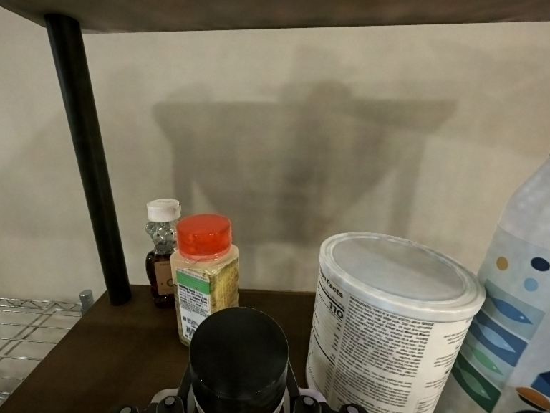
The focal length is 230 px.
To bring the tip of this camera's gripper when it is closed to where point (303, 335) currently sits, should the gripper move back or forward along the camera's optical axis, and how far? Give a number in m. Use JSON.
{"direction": "forward", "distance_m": 0.132}

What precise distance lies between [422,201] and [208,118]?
39.7 centimetres

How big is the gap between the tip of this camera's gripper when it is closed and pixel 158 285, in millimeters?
183

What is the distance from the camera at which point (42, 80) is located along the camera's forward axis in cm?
32.3

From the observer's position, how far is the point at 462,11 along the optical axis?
0.791 feet

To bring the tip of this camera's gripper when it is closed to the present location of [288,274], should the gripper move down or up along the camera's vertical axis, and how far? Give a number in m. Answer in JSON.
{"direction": "down", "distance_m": 0.029}

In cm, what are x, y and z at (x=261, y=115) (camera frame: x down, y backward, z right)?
(-14.9, -37.8, -2.9)

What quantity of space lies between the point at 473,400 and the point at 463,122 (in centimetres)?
38.4

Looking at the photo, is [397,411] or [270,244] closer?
[397,411]

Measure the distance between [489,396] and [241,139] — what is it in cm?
37.4

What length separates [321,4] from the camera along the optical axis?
20.7 cm

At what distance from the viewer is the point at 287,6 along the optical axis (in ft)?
0.670

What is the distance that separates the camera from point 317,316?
0.662 feet

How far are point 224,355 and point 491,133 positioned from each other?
509 millimetres

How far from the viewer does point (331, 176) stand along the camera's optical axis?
1.374 feet

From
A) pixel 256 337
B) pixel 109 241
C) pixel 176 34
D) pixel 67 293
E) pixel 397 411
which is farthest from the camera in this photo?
pixel 67 293

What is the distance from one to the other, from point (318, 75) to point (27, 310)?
2.607 ft

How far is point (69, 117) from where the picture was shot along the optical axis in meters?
0.208

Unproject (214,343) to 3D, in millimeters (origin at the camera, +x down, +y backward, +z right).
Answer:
(76, -121, -35)

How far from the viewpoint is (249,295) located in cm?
33.8

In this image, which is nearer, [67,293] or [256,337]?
[256,337]

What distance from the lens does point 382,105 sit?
0.393 metres

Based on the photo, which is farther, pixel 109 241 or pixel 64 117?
pixel 64 117

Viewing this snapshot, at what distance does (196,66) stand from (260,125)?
0.137 meters

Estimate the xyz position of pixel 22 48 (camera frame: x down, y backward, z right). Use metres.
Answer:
(-0.259, -0.307, -0.416)

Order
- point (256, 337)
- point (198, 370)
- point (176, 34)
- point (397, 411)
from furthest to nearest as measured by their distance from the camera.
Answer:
point (176, 34) → point (397, 411) → point (256, 337) → point (198, 370)

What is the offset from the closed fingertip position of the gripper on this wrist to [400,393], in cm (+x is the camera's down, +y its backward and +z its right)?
(1.5, -1.5, 10.7)
